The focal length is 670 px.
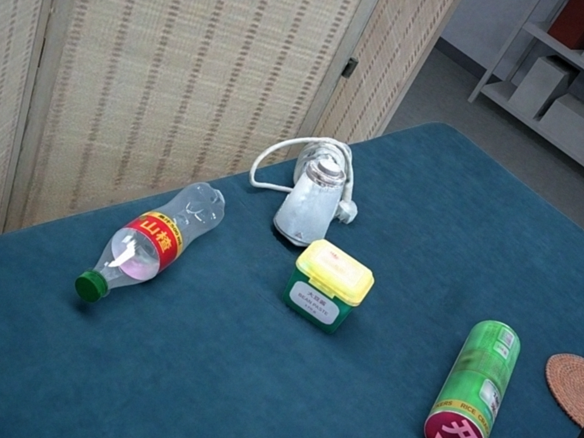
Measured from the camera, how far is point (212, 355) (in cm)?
70.6

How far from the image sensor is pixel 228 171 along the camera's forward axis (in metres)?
1.26

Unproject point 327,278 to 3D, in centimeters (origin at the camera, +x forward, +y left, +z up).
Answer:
(76.9, -4.1, -6.8)

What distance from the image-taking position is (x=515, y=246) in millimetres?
1179

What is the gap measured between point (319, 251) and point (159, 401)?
262 mm

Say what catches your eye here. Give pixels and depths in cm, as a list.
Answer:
- white handheld appliance (303, 225): 88.3 cm
- green box (316, 313): 79.7 cm
- green canister (464, 399): 72.0 cm
- clear plastic bottle (125, 260): 68.6 cm

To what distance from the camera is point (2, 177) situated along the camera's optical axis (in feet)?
3.65

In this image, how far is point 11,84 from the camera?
3.220 feet

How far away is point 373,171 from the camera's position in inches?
46.12

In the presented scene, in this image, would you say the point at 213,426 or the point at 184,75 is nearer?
the point at 213,426

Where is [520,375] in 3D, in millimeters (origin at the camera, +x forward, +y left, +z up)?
(901, -306, -209)

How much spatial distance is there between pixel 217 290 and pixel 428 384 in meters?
0.28

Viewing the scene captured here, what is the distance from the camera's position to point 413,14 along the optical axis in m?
1.82

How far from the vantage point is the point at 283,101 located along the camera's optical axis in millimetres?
1191

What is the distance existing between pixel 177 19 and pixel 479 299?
62.9 cm

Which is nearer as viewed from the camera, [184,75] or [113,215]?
[113,215]

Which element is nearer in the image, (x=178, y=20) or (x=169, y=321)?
(x=169, y=321)

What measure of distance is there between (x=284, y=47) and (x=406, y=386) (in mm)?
602
